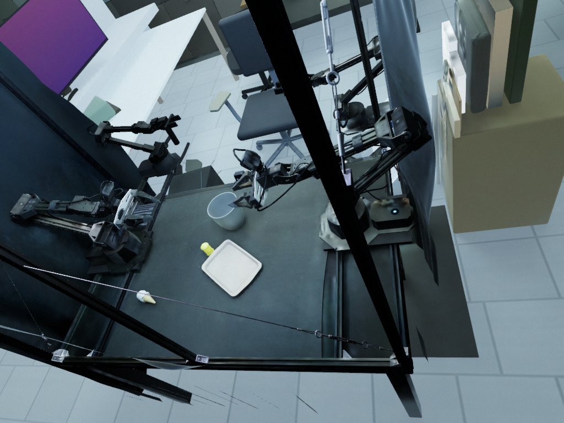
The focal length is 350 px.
delta depth the grey round container located at (235, 220) vs the spot at pixel (237, 363)?
A: 30 cm B: 14 cm
-> A: 30 cm
Which is the far one, the thin rectangular slab located at (458, 105) or the spot at pixel (297, 316)?
A: the thin rectangular slab located at (458, 105) B: the spot at pixel (297, 316)
-> A: the thin rectangular slab located at (458, 105)
Compute the norm of the vector from the shallow rectangular tray located at (237, 271) to the spot at pixel (237, 363).
A: 19 cm B: 32 cm C: 53 cm D: 90 cm
-> B: 32 cm
Give an estimate of the distance between the thin rectangular slab located at (458, 105) and the spot at pixel (109, 268).
A: 317 cm B: 150 cm C: 71 cm D: 668 cm
-> B: 150 cm
What's the distance to the shallow rectangular tray located at (237, 271) from the camera position?
A: 531 cm B: 122 cm C: 255 cm D: 59 cm
-> B: 122 cm
In this picture, how far from the camera is the spot at pixel (352, 294)?
A: 210 cm B: 24 cm C: 102 cm D: 50 cm
-> C: 102 cm
Estimate the camera's range to the spot at pixel (403, 14).
A: 71 cm B: 115 cm
-> A: 71 cm
Tell me how far into the scene the spot at pixel (207, 313) sits, measured from the camera.
A: 117 cm B: 227 cm C: 31 cm D: 60 cm
-> A: 117 cm
